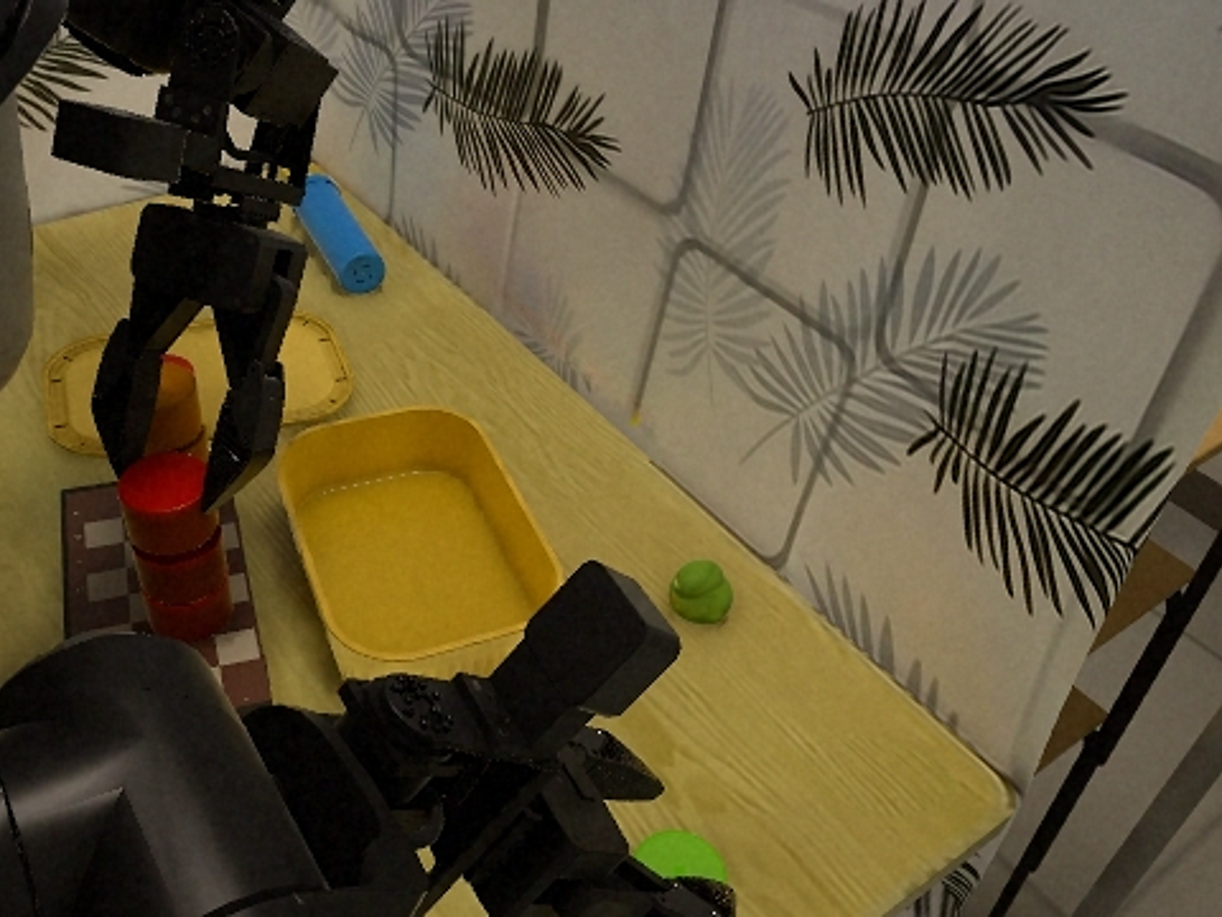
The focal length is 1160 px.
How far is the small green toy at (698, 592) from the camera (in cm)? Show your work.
Physical span ≈ 4.7 cm
Edge pixels: (667, 592), (733, 592)
Span in the image = 733 - 667 = 66 px
Distance from the camera = focal length · physical span / span in the image = 1160 · 4.7 / 66 = 82.6 cm
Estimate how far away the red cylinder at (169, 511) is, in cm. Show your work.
Physical span ≈ 6.3 cm
Edge pixels: (155, 453), (180, 552)
Span in the image = √((180 - 155)² + (552 - 453)²) = 102 px
Distance from the camera = focal length · physical span / span in the image = 1160 · 6.3 / 102 = 71.6 cm
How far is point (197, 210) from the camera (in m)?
0.654
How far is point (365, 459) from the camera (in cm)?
91.9
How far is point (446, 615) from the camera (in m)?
0.830
